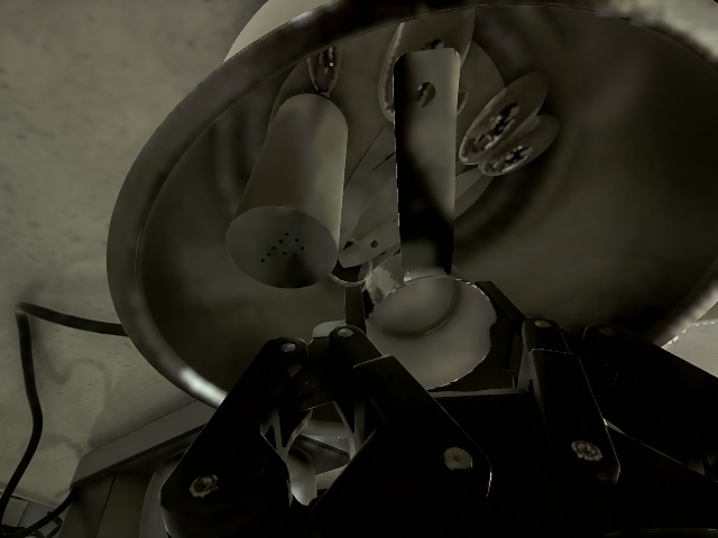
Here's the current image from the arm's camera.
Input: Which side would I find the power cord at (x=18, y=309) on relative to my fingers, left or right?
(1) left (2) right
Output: (1)
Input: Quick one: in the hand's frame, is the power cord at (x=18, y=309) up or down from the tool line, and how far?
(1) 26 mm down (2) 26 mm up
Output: (1)
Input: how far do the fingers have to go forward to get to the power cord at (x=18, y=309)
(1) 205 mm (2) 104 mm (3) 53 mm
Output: (3)
